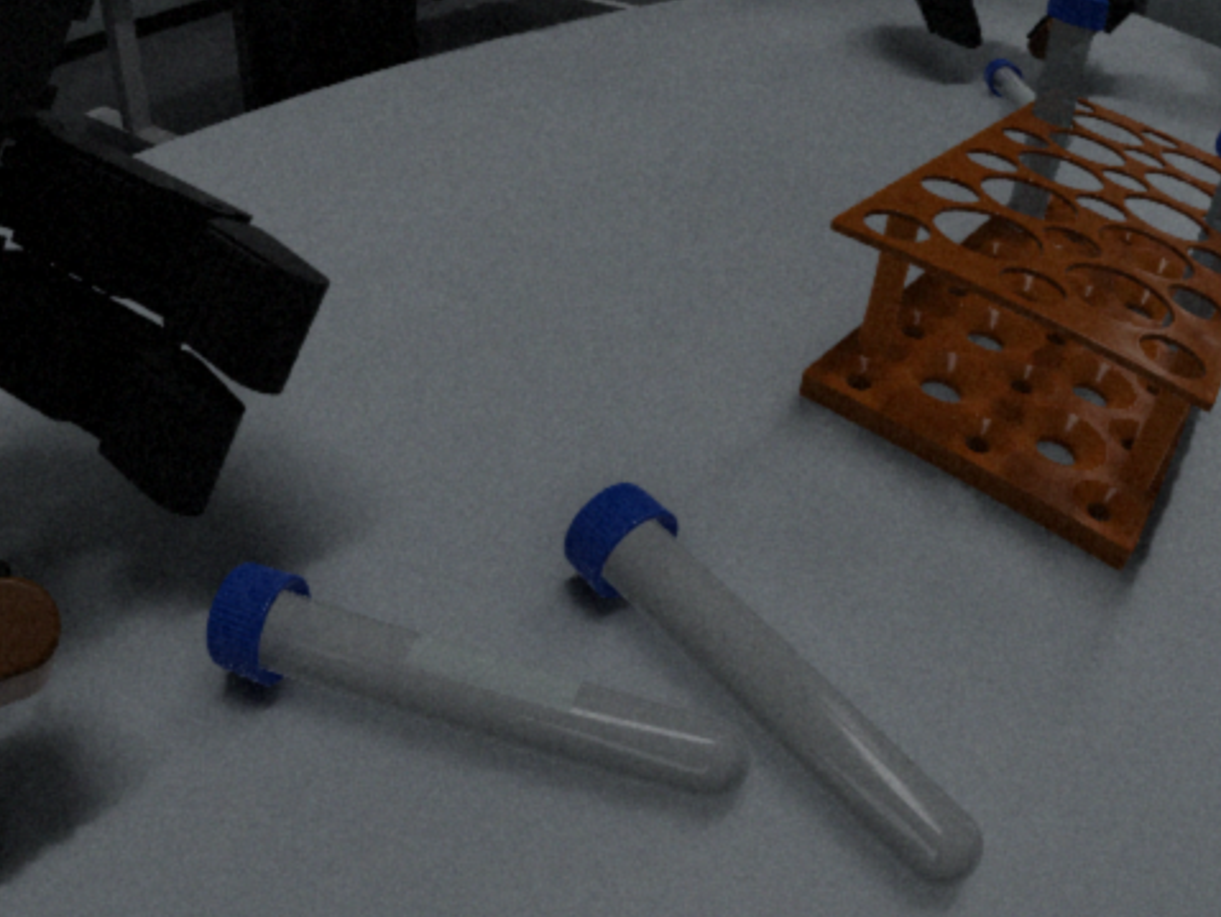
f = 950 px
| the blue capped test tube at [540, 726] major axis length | 8.9 centimetres |
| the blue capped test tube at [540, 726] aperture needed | 1.5 centimetres |
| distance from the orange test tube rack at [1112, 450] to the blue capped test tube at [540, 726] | 17.5 centimetres |
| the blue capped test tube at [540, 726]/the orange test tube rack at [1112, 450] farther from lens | the orange test tube rack |
